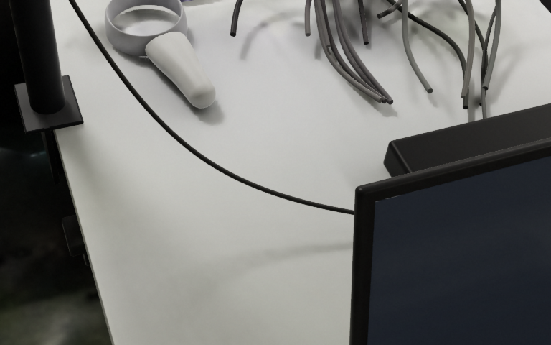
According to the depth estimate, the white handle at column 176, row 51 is 31.7 inches from the camera.
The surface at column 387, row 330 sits 19.8 inches from the camera.
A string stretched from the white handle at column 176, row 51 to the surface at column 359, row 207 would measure 16.4 inches.
